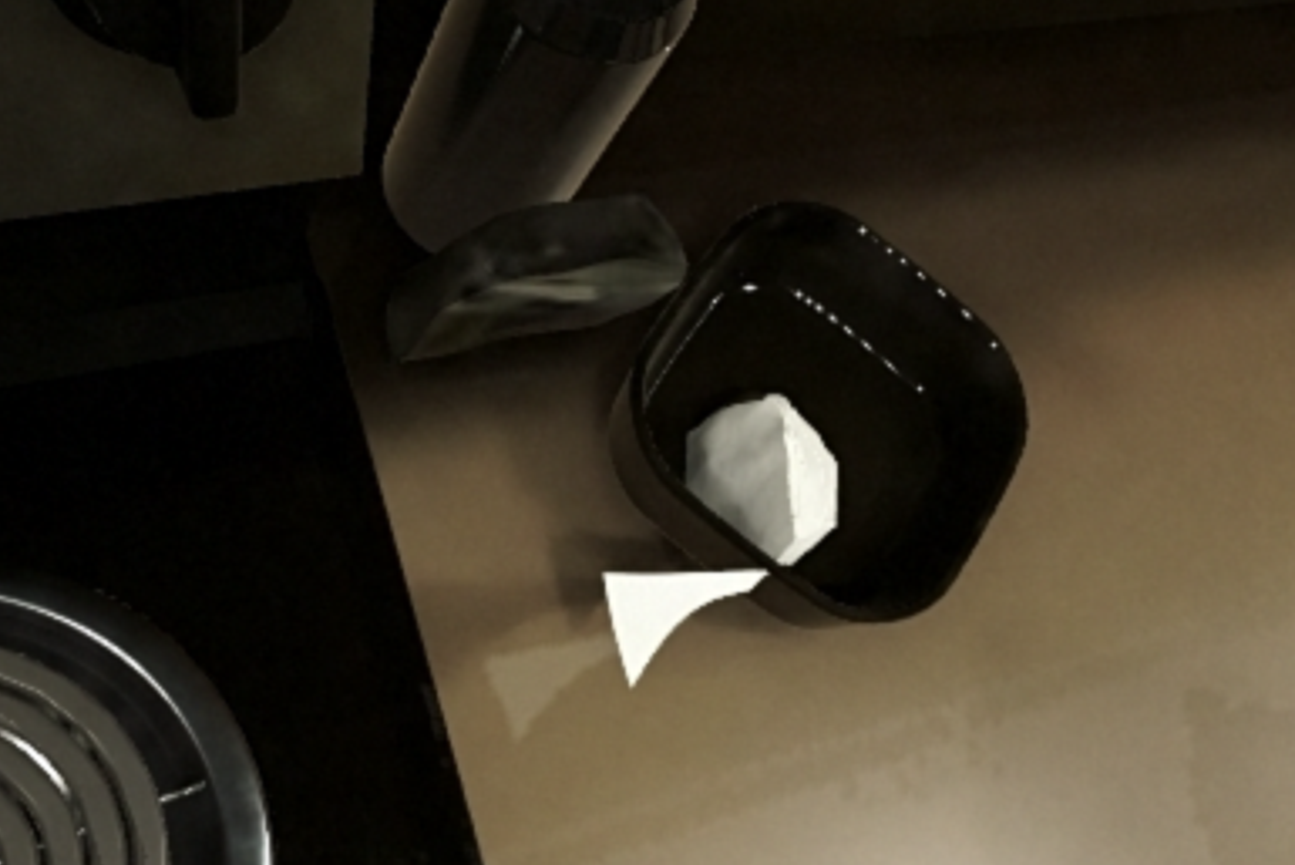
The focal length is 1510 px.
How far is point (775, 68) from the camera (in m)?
0.61
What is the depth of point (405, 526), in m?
0.49
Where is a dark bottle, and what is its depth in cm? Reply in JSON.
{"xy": [523, 68], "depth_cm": 41.9}
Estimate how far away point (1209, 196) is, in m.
0.67
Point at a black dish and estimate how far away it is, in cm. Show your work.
Position in the image: (903, 493)
Edges: (666, 308), (978, 538)
Size in the image = sqrt((978 - 666)^2 + (538 - 308)^2) = 388 px
Physical size: about 13.3 cm
Distance from the camera = focal length * physical size / size in the image = 1510 * 13.3 / 388 = 51.8 cm
